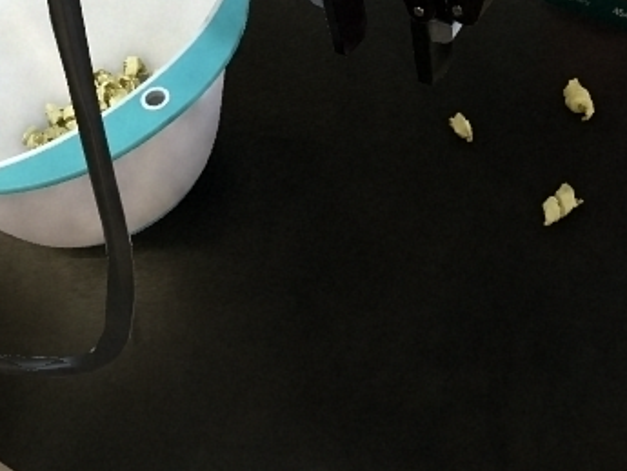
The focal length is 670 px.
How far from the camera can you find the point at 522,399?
354mm

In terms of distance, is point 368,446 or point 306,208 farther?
point 306,208

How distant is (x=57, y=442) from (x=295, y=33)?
40.1cm

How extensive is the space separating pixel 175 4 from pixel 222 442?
1.092ft

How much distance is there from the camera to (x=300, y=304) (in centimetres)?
42.1

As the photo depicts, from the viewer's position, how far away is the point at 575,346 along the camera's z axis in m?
0.364

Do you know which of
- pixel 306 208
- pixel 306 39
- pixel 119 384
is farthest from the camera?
pixel 306 39

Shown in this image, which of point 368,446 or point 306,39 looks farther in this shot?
point 306,39

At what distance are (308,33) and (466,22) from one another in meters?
0.363

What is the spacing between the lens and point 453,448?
0.346m

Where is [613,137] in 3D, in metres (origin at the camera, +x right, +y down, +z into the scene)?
(0.214, -0.063, 0.443)

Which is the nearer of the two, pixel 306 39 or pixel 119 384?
pixel 119 384

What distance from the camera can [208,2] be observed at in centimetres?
46.3

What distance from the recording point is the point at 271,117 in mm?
530

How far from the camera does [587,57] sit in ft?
1.619

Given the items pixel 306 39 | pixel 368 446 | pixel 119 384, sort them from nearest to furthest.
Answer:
pixel 368 446 → pixel 119 384 → pixel 306 39

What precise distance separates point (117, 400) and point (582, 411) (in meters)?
0.275

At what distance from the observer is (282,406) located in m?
0.382

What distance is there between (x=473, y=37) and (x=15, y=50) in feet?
1.295

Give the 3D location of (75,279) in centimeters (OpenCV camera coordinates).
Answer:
(-17.3, 3.4, 47.0)

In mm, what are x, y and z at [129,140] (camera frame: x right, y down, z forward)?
(-88, -45, 311)

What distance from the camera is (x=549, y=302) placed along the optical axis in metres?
0.384

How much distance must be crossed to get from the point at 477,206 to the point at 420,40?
0.186 meters
